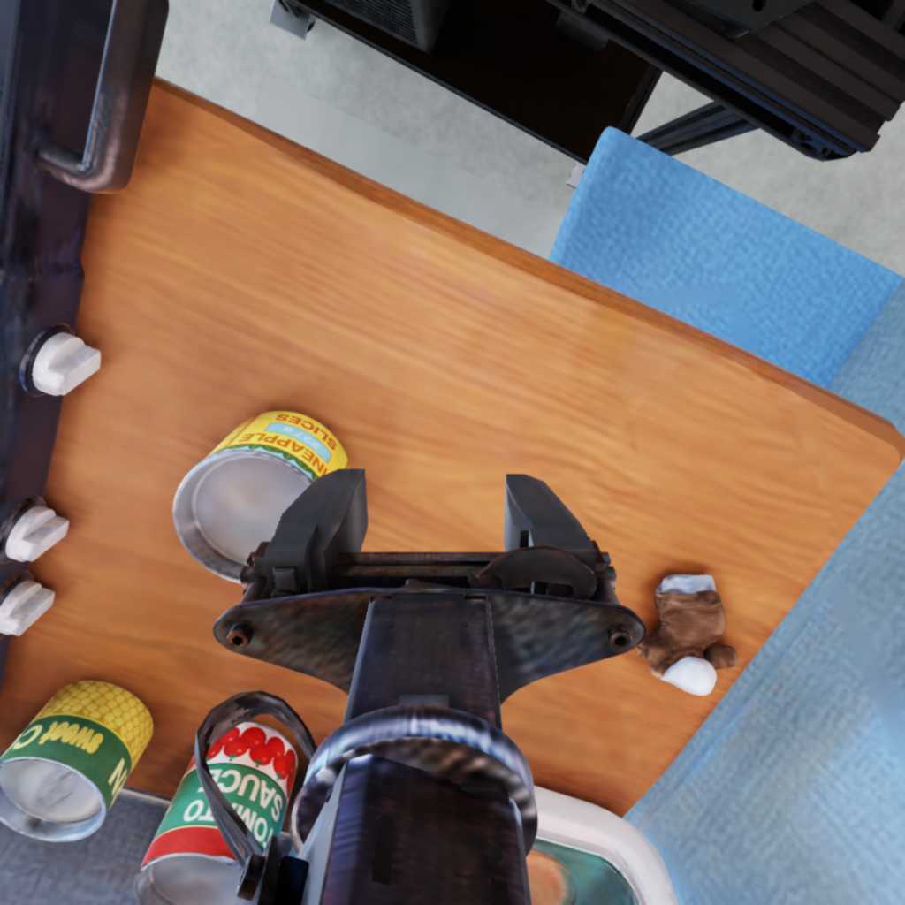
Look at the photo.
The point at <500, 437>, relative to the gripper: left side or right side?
right
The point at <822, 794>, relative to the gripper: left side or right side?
right
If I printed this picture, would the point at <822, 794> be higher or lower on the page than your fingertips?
lower
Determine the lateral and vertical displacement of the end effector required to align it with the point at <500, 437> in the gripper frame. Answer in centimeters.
3.1 cm to the right / 1.0 cm down
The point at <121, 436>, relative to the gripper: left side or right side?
left
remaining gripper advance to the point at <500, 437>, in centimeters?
9.7 cm
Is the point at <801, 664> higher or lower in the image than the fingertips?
lower
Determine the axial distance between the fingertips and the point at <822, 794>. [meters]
0.091 m
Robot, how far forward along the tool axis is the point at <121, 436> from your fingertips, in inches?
3.8 in
